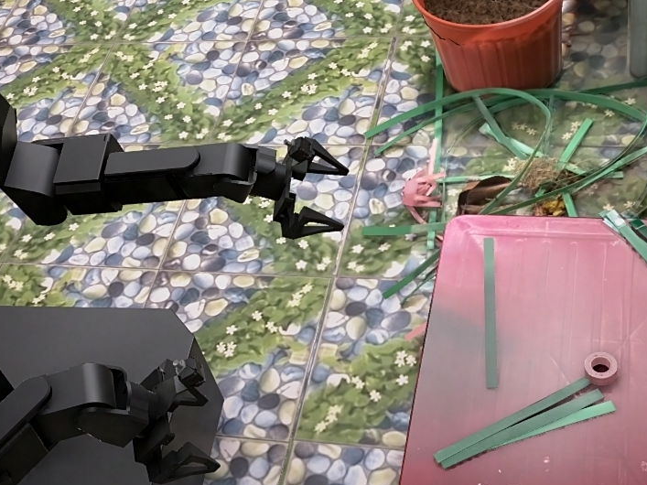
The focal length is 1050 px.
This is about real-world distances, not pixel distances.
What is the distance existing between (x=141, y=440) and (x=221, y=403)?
73.9 centimetres

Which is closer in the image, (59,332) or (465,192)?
(59,332)

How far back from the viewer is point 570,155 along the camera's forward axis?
2.308 meters

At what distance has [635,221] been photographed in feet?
5.017

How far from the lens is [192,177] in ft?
4.993

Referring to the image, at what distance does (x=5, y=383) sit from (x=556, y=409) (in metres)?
0.916

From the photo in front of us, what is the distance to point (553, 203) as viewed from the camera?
223.1 cm

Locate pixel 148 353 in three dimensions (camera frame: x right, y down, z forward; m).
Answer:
(-0.311, 0.198, 1.854)

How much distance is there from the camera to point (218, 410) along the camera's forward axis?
197.9 centimetres

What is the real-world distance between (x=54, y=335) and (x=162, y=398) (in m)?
0.733

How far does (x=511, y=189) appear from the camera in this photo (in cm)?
221.4

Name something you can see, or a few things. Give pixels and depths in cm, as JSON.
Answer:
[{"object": "arched strap", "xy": [609, 101], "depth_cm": 237.6}, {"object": "green strip", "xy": [517, 429], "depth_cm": 134.4}, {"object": "orange plant pot", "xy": [512, 41], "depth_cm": 231.1}]

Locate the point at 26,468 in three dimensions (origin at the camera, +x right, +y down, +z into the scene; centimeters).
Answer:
(-34.1, 26.0, 119.7)

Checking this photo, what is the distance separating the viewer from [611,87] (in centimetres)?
242.9

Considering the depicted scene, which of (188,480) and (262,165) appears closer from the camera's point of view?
(262,165)

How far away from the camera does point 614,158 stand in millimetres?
2264

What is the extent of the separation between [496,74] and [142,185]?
3.654 ft
